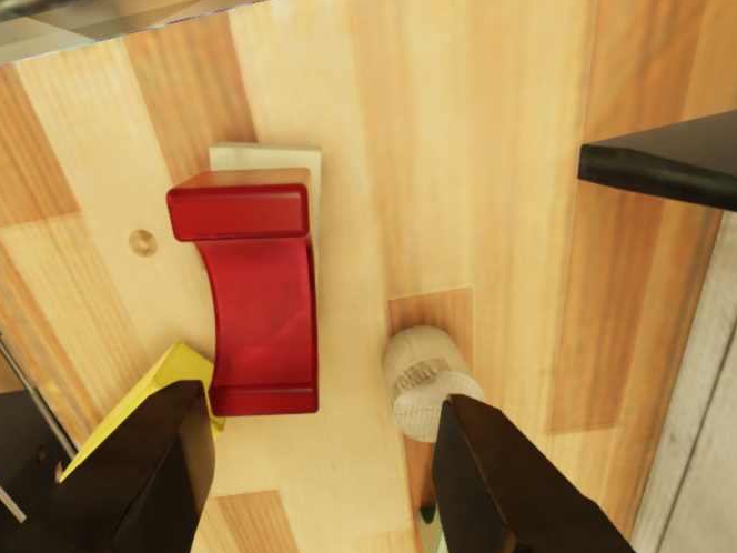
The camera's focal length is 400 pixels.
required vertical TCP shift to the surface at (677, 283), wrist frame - up 0.5 inches
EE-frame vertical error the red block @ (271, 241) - up 1.5 inches
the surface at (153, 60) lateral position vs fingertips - left 1.8 inches
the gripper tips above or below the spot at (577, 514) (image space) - above
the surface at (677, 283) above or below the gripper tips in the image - above
